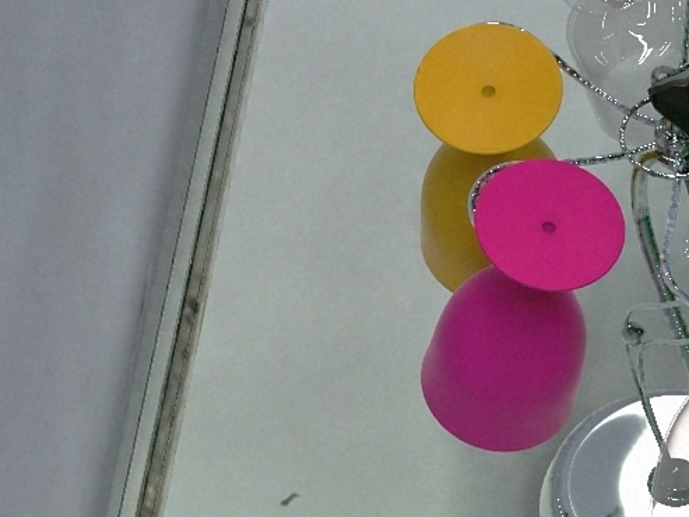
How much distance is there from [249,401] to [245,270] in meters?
0.095

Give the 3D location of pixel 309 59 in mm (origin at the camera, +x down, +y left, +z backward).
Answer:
(-124, 22, -2623)

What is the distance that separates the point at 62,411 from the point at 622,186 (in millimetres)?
436

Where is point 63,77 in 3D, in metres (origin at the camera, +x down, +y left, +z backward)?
(-0.095, 0.147, -2.200)

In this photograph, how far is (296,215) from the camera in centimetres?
255.5

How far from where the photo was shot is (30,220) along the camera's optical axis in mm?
2147

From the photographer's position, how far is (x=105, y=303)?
94.16 inches

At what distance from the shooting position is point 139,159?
96.77 inches

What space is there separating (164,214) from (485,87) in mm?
463

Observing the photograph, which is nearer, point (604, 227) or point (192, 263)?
point (604, 227)

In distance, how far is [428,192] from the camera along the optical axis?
222.7 centimetres

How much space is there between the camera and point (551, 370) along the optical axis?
7.061 ft

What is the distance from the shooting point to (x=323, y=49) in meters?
2.627

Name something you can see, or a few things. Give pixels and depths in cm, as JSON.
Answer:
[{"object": "pink wine glass", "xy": [519, 359], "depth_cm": 214.3}]

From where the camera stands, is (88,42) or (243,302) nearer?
(88,42)

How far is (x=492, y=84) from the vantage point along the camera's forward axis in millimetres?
2143

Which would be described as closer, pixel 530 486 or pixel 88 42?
pixel 88 42

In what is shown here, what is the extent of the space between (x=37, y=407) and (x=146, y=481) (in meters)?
0.268
